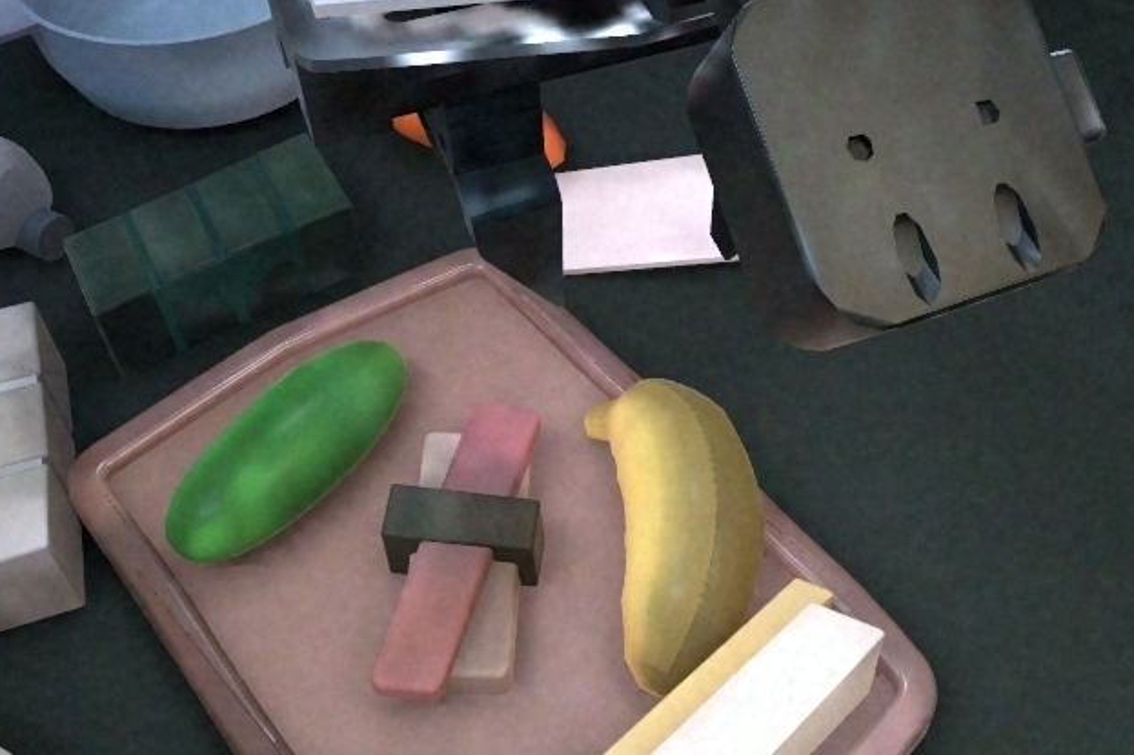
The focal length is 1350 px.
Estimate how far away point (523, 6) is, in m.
0.239
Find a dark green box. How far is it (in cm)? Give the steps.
Position in the image: (299, 221)
Opposite edges: (91, 310), (345, 195)
Size in the image = √((345 - 91)² + (310 - 195)²) = 279 px
Physical size ≈ 8.5 cm
Depth = focal length · physical size / size in the image = 1350 · 8.5 / 279 = 41.1 cm
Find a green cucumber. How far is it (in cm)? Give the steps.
Position in the image: (268, 490)
Opposite edges: (182, 555), (391, 346)
Size in the image = √((391 - 182)² + (555 - 346)²) = 296 px
Physical size ≈ 8.3 cm
Depth = focal length · physical size / size in the image = 1350 · 8.3 / 296 = 37.9 cm
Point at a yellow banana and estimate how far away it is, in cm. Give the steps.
Position in the image: (670, 439)
Opposite edges: (624, 543), (764, 519)
Size in the image = √((764 - 624)² + (543 - 519)²) = 142 px
Physical size ≈ 3.8 cm
Depth = focal length · physical size / size in the image = 1350 · 3.8 / 142 = 36.1 cm
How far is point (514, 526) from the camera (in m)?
0.359
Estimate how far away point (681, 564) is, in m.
0.342
